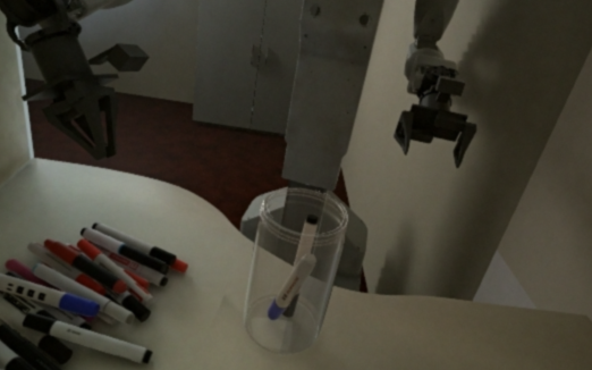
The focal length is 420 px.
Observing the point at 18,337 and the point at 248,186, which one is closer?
the point at 18,337

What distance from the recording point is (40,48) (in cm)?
48.2

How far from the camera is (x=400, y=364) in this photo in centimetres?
51.6

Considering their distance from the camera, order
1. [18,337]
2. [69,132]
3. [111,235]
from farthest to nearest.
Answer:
[111,235] → [69,132] → [18,337]

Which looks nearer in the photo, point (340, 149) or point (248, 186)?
point (340, 149)

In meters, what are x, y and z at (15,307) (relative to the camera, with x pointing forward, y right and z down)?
(0.478, -0.321, 0.138)

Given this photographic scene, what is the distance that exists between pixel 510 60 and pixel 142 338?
3.172ft

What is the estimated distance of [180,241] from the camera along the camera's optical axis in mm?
640

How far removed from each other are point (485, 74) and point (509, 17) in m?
0.147

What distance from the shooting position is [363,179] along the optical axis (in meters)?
2.267

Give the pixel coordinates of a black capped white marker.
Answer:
(146, 249)

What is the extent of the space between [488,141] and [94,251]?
912 millimetres

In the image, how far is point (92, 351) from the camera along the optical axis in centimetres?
46.0

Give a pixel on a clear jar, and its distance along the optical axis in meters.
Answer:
(294, 288), 0.443 meters

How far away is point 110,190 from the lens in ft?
2.376

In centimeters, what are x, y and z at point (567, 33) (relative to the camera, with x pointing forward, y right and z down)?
(79.5, 52.4, -29.3)

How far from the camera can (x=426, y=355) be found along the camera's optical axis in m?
0.535

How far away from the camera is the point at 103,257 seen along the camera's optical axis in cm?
54.3

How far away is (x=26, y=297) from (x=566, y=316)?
0.733 m
